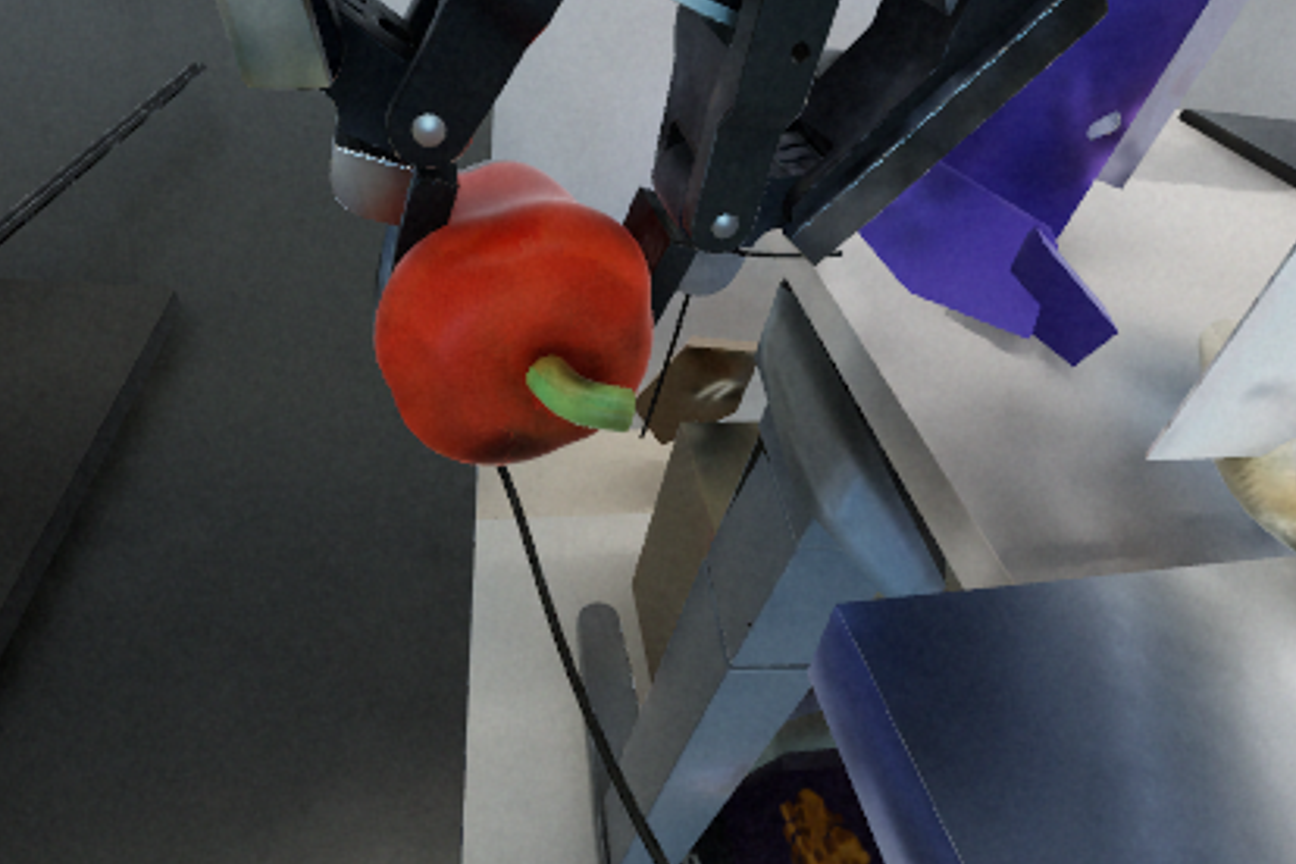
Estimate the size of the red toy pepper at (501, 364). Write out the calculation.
True span ~ 4.8 cm
Edge pixels: (442, 453), (602, 213)
Apparent span = sqrt((602 - 442)**2 + (453 - 213)**2) = 288 px
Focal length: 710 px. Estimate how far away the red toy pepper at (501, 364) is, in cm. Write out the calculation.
Depth = focal length * true span / apparent span = 710 * 4.8 / 288 = 11.8 cm
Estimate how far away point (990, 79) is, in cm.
11.6
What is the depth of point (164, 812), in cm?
22.7
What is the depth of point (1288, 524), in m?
0.185
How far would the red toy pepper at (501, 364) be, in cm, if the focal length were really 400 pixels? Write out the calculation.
Depth = focal length * true span / apparent span = 400 * 4.8 / 288 = 6.7 cm
